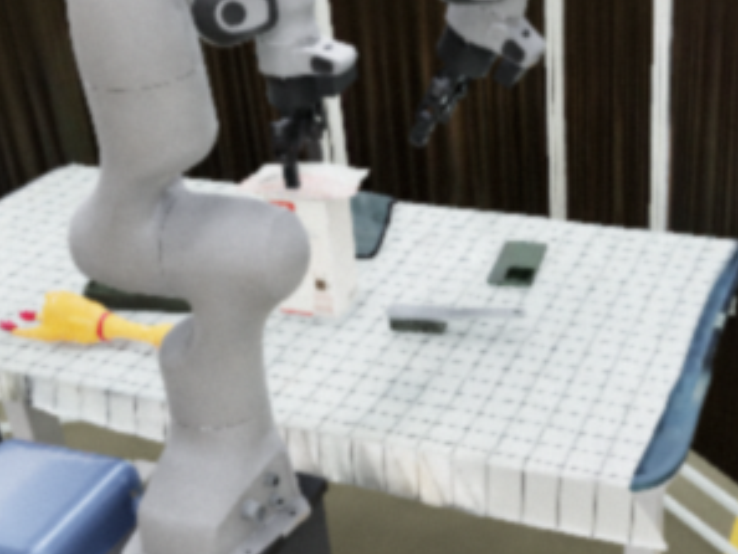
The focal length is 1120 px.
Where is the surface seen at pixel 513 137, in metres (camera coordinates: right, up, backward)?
(0.318, 0.306, -2.481)

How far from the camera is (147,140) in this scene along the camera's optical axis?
1.064 metres

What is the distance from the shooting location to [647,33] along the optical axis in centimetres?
195.5

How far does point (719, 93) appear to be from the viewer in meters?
1.823

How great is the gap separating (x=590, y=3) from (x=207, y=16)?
97.9 centimetres

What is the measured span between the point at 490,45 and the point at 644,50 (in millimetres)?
664

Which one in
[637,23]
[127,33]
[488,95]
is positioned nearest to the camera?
[127,33]

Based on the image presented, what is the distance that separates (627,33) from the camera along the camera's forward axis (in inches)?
80.47

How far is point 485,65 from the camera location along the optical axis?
1.458 m

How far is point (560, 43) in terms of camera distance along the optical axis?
7.824 feet

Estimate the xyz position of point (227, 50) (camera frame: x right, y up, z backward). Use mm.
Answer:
(-285, 461, -2398)

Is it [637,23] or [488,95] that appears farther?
[488,95]

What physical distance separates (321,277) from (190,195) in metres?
0.551

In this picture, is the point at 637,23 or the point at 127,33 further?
the point at 637,23

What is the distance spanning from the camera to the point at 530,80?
95.89 inches

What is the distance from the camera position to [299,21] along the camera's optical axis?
5.054ft

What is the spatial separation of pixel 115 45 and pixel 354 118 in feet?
4.361
